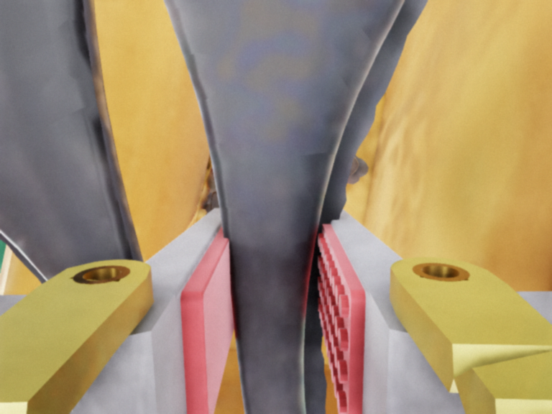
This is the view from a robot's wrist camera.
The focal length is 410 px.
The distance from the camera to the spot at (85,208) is 8 centimeters.
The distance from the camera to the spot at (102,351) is 3 centimeters.
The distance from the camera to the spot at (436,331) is 3 centimeters.
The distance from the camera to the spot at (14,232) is 9 centimeters.
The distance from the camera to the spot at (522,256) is 28 centimeters.
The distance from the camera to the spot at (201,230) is 9 centimeters.
